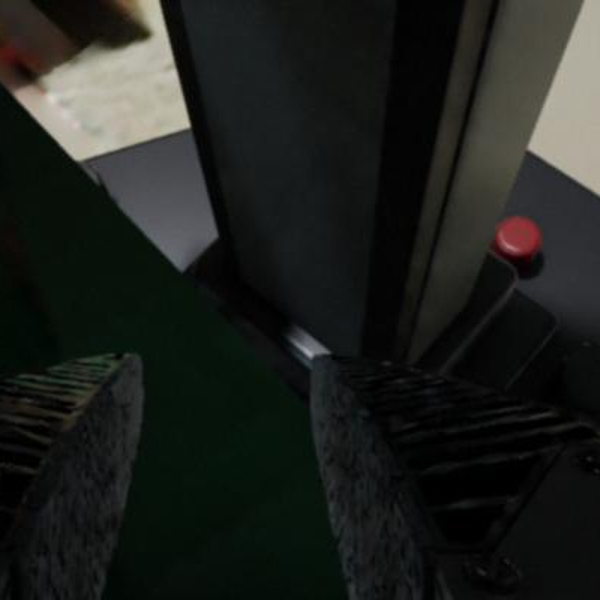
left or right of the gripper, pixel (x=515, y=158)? Right.
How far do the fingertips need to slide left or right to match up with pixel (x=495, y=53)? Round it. 8 centimetres right.
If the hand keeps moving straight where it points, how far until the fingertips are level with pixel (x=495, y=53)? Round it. 15 centimetres.
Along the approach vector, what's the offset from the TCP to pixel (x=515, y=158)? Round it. 26 centimetres.
